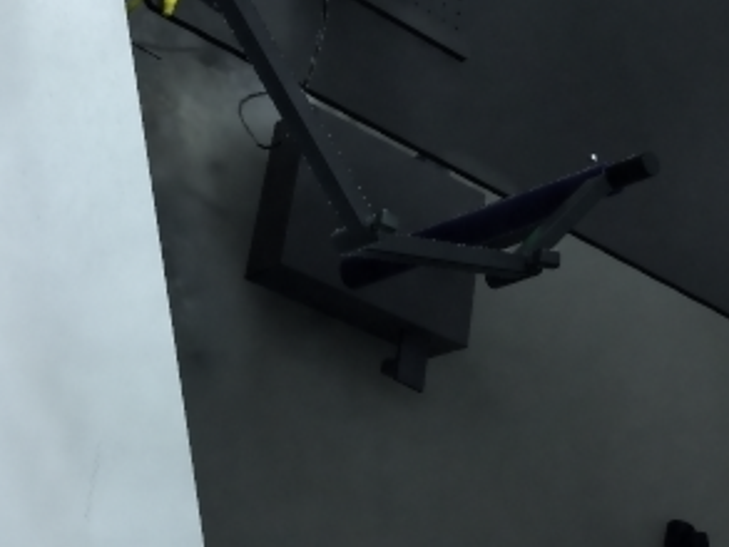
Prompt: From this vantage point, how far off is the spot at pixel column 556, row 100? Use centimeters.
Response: 209 cm

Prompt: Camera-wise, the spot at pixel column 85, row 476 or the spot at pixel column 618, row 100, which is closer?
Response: The spot at pixel column 85, row 476

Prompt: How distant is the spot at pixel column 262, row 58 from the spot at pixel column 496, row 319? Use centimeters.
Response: 197 cm

